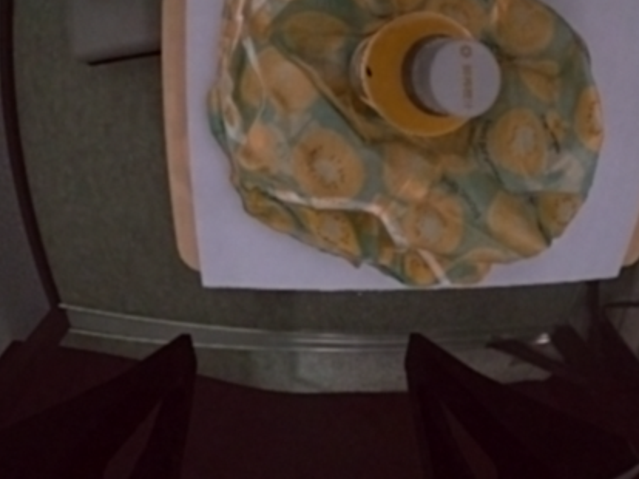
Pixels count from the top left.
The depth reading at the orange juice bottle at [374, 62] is 144 mm.
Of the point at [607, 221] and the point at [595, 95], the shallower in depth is the point at [595, 95].
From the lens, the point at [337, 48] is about 244 mm away.
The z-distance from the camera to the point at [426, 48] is 120 mm.
